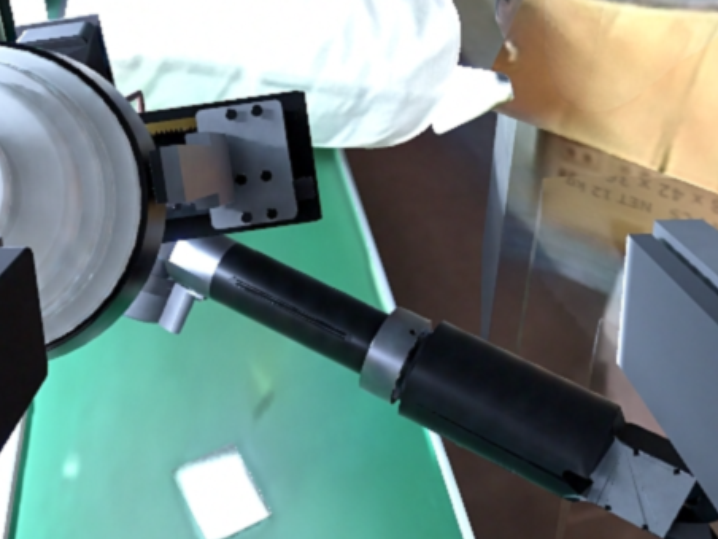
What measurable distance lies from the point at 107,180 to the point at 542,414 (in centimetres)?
28.5

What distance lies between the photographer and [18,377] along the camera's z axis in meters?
0.073

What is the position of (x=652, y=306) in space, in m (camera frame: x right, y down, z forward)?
(0.023, 0.003, 0.073)

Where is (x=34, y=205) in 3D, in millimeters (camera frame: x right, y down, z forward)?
(-66, -13, 182)

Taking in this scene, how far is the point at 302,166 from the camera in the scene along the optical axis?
300 mm

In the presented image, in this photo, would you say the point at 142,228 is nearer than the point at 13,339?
No

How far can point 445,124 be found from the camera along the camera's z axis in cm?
109.8

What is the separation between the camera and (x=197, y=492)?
696 millimetres

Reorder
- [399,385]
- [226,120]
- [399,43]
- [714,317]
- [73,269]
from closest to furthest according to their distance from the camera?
[714,317]
[73,269]
[226,120]
[399,385]
[399,43]

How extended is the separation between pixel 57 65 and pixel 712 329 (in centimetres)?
17.5

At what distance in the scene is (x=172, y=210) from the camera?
0.968 feet

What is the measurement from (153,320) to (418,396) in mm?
157

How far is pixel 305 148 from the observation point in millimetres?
299

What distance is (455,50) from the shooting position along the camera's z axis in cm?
101.2

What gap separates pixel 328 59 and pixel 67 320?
792mm

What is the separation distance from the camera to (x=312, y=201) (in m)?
0.301

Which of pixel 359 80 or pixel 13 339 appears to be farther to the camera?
pixel 359 80
